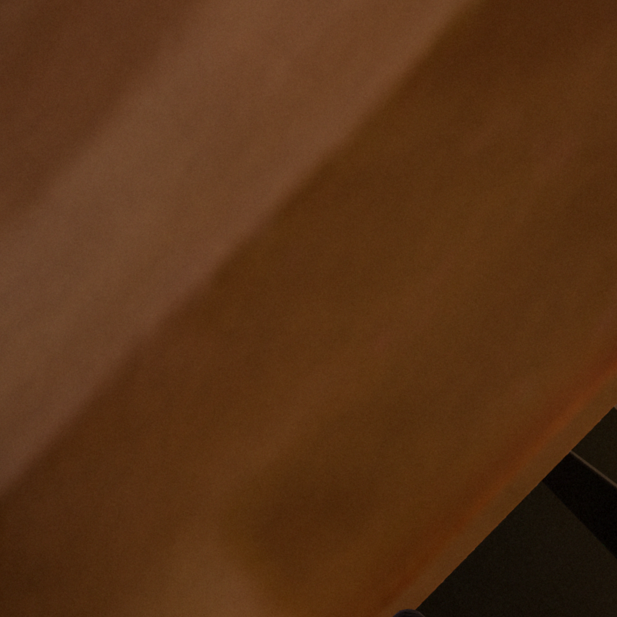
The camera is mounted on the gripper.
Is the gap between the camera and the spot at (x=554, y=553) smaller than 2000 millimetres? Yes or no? Yes
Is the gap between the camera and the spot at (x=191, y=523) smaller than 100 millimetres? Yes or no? No
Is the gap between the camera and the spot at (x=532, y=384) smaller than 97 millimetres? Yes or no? No
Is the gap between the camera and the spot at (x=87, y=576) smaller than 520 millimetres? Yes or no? Yes
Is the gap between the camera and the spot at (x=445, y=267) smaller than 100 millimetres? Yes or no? No
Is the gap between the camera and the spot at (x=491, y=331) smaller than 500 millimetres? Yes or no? Yes
